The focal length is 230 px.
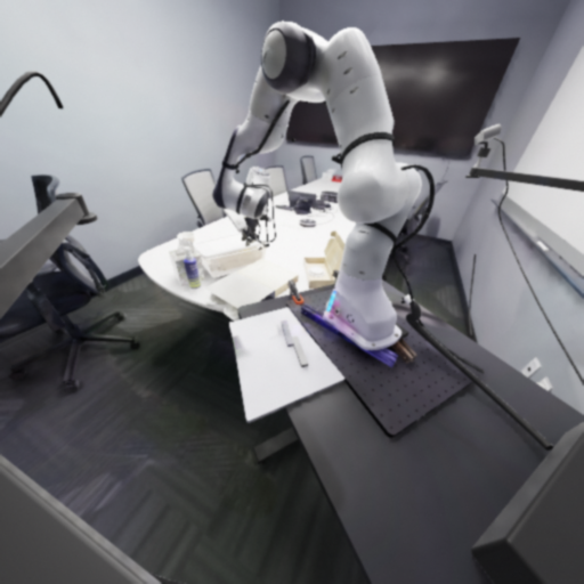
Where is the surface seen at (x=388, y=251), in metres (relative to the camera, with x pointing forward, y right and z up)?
(0.534, 0.225, 0.095)

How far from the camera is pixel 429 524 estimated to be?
348 mm

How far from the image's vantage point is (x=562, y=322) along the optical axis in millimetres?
1045

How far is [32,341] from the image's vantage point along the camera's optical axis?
1628 millimetres

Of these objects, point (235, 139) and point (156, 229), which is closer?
point (235, 139)

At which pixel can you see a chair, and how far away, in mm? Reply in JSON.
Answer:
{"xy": [70, 285], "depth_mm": 1318}

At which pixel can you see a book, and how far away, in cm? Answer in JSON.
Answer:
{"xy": [235, 284], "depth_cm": 101.1}

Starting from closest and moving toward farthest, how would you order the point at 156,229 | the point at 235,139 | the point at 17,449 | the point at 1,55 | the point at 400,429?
1. the point at 400,429
2. the point at 235,139
3. the point at 17,449
4. the point at 1,55
5. the point at 156,229

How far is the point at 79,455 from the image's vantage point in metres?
1.100

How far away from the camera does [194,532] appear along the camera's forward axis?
0.917 meters

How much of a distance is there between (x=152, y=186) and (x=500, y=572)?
9.534 feet

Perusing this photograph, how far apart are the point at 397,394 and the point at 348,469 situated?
19.4 centimetres

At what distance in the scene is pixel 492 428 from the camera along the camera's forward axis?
0.474 metres

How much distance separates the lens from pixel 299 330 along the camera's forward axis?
0.654 metres

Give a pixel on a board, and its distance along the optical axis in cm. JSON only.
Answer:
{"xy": [260, 345], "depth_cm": 59.8}

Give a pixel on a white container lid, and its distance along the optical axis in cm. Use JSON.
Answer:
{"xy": [209, 251], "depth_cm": 108.5}

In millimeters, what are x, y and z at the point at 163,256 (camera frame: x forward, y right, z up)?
(1275, -715, 200)

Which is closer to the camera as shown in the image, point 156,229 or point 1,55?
point 1,55

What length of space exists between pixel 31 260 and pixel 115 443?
1.391m

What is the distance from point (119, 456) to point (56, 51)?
243.7cm

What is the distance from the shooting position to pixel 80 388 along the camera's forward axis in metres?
1.370
